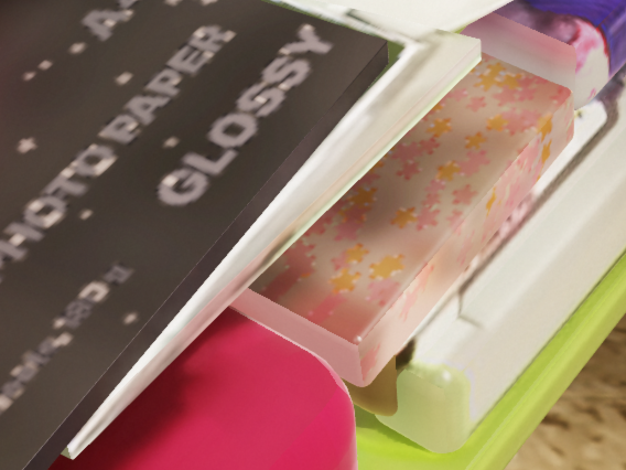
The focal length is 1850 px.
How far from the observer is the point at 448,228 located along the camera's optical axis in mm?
898

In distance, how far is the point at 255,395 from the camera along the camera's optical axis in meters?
0.832

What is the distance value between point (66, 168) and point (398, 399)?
1.253 ft

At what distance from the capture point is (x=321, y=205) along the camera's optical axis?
1.945ft

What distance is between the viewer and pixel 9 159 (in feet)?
1.956

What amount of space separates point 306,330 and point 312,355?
0.022m

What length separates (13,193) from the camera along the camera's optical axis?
23.07 inches

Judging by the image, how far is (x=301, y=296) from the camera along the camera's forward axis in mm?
881

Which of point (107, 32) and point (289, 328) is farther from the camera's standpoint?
point (289, 328)

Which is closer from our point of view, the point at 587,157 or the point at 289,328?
the point at 289,328

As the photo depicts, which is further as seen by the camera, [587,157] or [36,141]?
[587,157]

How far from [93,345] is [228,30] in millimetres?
139

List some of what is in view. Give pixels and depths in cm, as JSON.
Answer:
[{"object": "paper pack", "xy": [443, 61], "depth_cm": 62.6}]

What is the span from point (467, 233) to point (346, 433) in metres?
0.124

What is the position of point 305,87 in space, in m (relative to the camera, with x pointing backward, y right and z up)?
(-0.607, -0.002, 0.048)

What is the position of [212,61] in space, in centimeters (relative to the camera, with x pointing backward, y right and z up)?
(-62.0, -3.4, 5.8)

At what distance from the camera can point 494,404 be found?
3.159 ft

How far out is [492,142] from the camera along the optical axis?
0.930 meters
